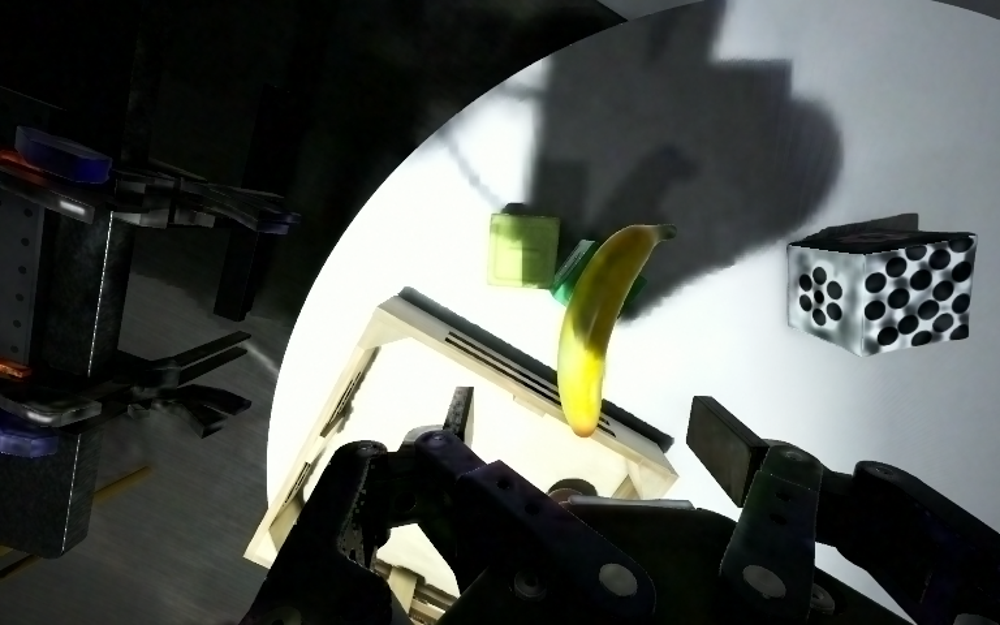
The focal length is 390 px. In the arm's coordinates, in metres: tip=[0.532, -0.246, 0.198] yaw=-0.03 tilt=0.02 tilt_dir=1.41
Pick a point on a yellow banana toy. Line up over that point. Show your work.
Yellow banana toy: at (594, 330)
Where the gripper would land: (538, 306)
Gap right in the picture ~ 0.032 m
Gap up in the picture ~ 0.003 m
Picture right, in the arm's axes = (cos(yaw), sin(yaw)) = (cos(-0.03), sin(-0.03)) = (1.000, -0.030)
Picture up, in the arm's axes = (-sin(yaw), cos(yaw)) = (0.030, 1.000)
Move = gap right * picture right + gap up * picture up = 0.032 * (1.000, -0.030) + 0.003 * (0.030, 1.000) = (0.032, 0.002) m
New position = tip + move = (0.532, -0.246) + (0.032, 0.002) = (0.564, -0.244) m
Length of the move = sqrt(0.032**2 + 0.002**2) = 0.032 m
Lined up before the move (within 0.02 m)? 0.032 >= 0.02, so no
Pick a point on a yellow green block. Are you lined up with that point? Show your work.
Yellow green block: at (531, 254)
Where the gripper would land: (538, 306)
Gap right in the picture ~ -0.012 m
Gap up in the picture ~ 0.052 m
Picture right, in the arm's axes = (cos(yaw), sin(yaw)) = (cos(-0.03), sin(-0.03)) = (1.000, -0.030)
Picture up, in the arm's axes = (-sin(yaw), cos(yaw)) = (0.030, 1.000)
Move = gap right * picture right + gap up * picture up = -0.012 * (1.000, -0.030) + 0.052 * (0.030, 1.000) = (-0.010, 0.052) m
New position = tip + move = (0.532, -0.246) + (-0.010, 0.052) = (0.522, -0.194) m
Length of the move = sqrt((-0.010)**2 + 0.052**2) = 0.053 m
Lined up (within 0.02 m)? 0.053 >= 0.02, so no
